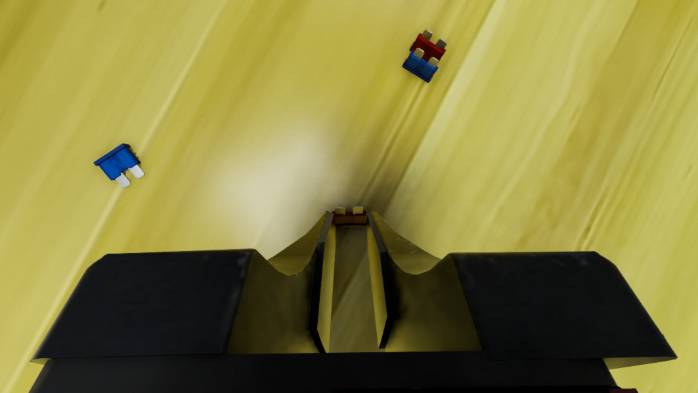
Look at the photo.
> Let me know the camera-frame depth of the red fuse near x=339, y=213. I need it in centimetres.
From the viewpoint of this photo, the red fuse near x=339, y=213 is 14.2 centimetres away.
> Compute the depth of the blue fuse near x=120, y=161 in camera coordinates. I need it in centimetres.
The distance between the lens and the blue fuse near x=120, y=161 is 15.2 centimetres.
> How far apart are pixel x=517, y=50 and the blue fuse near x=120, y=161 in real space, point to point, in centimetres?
distance from pixel x=517, y=50 to the blue fuse near x=120, y=161 is roughly 24.5 centimetres
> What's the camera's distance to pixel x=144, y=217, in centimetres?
Pixel x=144, y=217 sits 15.5 centimetres from the camera.
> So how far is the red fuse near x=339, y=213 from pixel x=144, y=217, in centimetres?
The straight-line distance between the red fuse near x=339, y=213 and pixel x=144, y=217 is 11.4 centimetres.
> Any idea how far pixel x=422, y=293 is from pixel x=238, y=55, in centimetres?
The segment joining pixel x=422, y=293 and pixel x=238, y=55 has a length of 16.9 centimetres.
